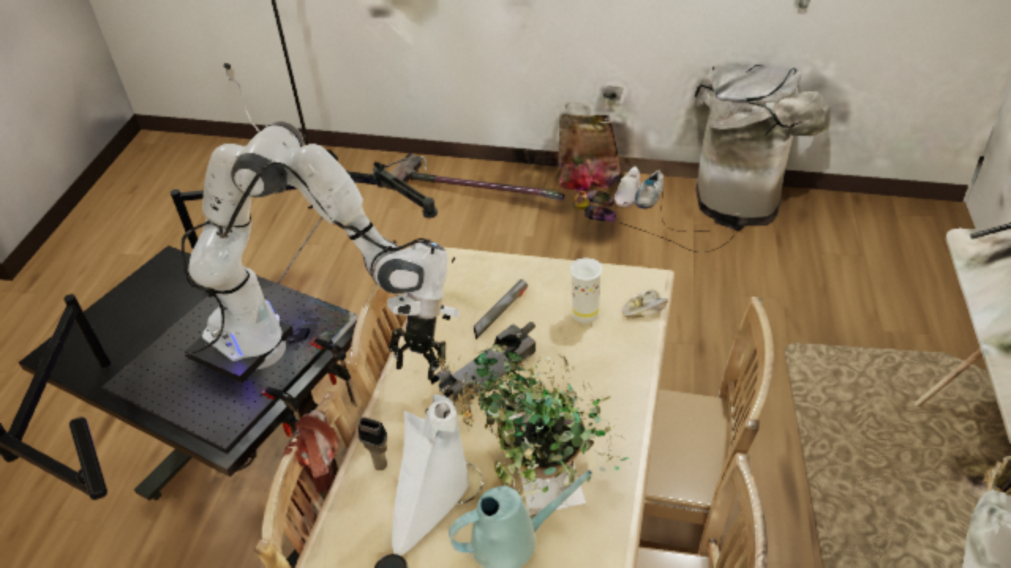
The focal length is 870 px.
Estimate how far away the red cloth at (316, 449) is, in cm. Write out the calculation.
Physical size ≈ 11.5 cm
Edges: (300, 465), (336, 432)
Size in the image = sqrt((336 - 300)^2 + (465 - 432)^2) = 49 px
Depth = focal length * physical size / size in the image = 870 * 11.5 / 49 = 204.2 cm
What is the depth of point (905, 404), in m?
3.09
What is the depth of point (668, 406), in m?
2.62
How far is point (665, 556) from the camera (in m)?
2.25
